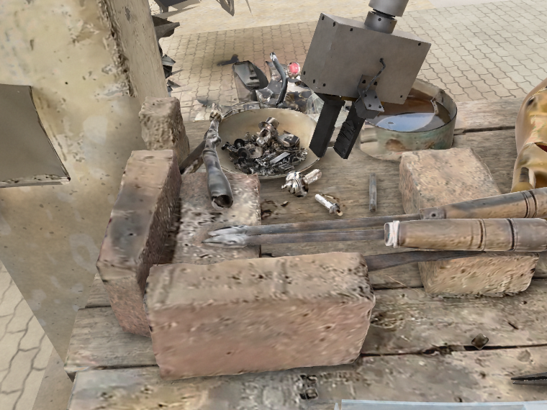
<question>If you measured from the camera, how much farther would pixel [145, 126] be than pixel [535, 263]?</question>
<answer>About 199 millimetres</answer>
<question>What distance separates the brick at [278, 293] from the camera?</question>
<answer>About 426 millimetres</answer>
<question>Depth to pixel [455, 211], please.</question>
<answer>About 517 millimetres</answer>
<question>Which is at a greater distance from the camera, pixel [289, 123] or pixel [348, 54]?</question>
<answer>Pixel [289, 123]</answer>
